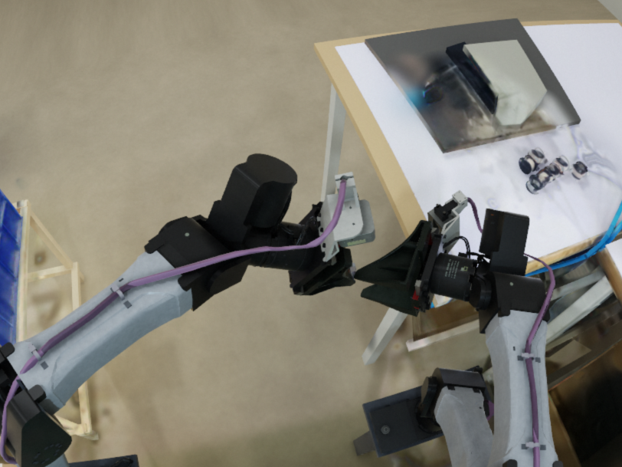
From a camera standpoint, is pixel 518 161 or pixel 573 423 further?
pixel 573 423

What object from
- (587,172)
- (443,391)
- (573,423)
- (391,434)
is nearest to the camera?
(443,391)

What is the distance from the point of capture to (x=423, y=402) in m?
0.671

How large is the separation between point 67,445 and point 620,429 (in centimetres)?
161.6

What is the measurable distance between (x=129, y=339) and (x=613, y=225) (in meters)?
0.906

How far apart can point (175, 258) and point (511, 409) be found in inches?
14.29

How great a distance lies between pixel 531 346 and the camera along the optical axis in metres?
0.460

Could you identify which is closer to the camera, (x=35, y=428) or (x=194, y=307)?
(x=35, y=428)

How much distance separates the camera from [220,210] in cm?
48.7

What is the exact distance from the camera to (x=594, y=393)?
133.6cm

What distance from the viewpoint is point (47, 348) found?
13.95 inches

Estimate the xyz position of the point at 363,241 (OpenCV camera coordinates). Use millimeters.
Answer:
(57, 9, 513)

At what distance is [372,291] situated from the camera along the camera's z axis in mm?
682

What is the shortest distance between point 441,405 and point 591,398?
1078 mm

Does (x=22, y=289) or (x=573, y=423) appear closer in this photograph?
(x=22, y=289)

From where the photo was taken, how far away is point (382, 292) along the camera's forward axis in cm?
67.7

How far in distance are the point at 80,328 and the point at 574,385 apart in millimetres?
1510

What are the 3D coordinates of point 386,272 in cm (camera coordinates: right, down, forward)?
(10.1, 5.2, 62.6)

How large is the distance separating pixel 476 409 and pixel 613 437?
113.1 cm

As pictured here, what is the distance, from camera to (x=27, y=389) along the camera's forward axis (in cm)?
33.3

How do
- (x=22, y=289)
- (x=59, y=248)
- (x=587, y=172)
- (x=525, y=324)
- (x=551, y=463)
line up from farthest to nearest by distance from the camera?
1. (x=59, y=248)
2. (x=22, y=289)
3. (x=587, y=172)
4. (x=525, y=324)
5. (x=551, y=463)

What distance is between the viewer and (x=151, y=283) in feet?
1.382

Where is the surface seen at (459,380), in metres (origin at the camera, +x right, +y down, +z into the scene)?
(0.219, 0.210, 0.644)
